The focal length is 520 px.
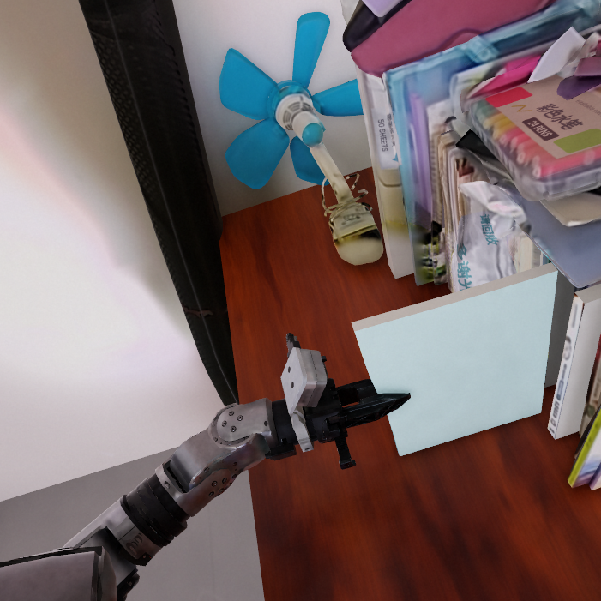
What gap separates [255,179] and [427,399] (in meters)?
0.582

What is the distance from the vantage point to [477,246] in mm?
537

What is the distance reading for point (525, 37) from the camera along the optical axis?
543 mm

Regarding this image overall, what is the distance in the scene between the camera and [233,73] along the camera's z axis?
2.768 ft

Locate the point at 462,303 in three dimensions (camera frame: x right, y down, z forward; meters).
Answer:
(0.144, 0.003, 0.462)

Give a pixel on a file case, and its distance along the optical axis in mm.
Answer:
(430,87), 566 mm

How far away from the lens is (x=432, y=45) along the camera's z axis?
0.549m

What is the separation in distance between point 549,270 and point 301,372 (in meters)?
0.237

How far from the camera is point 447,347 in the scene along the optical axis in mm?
502

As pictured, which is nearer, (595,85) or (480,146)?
(595,85)

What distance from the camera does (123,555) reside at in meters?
0.476

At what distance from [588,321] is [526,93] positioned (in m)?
0.229

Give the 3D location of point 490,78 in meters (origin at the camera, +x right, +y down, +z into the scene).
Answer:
(0.208, -0.242, 0.568)

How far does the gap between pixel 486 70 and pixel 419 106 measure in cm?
7.6

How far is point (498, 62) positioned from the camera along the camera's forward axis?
55.6 centimetres

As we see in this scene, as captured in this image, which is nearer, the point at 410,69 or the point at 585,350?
the point at 585,350

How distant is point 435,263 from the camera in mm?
755
